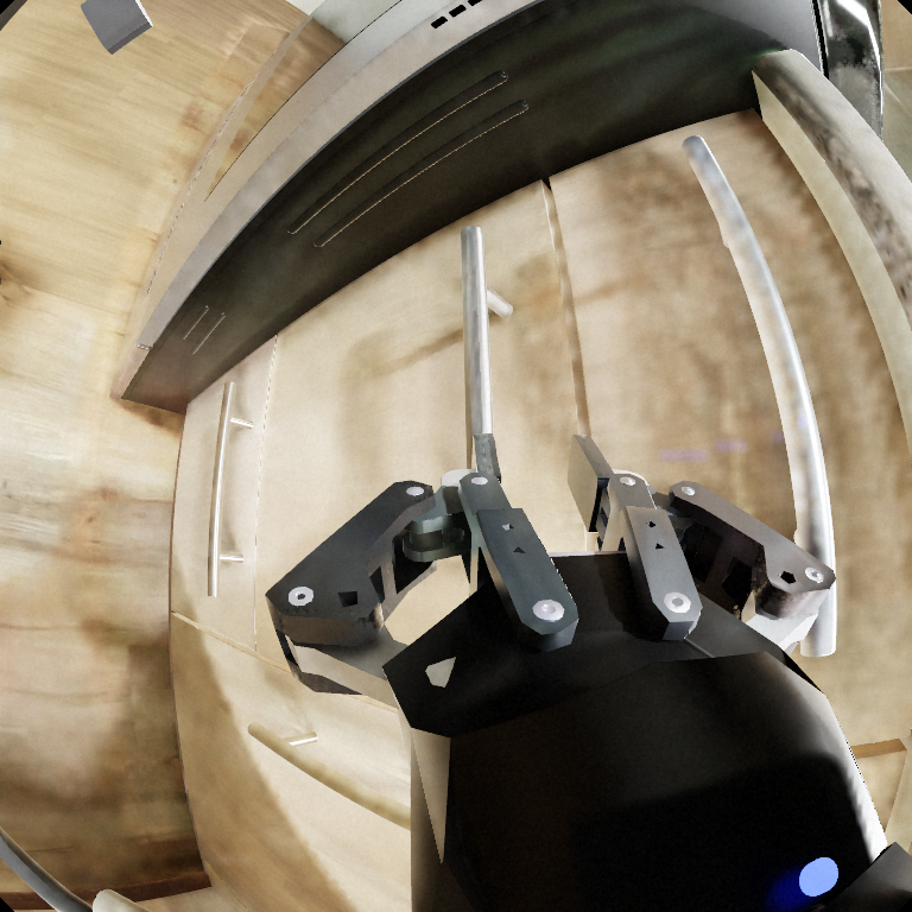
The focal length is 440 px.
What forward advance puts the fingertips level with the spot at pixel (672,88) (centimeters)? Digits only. 6.7
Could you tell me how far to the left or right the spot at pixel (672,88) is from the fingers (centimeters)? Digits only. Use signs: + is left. -8.5
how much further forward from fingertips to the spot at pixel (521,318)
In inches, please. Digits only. 2.9
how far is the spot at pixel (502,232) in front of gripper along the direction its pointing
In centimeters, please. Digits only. 11.9
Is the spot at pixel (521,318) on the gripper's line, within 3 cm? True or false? false
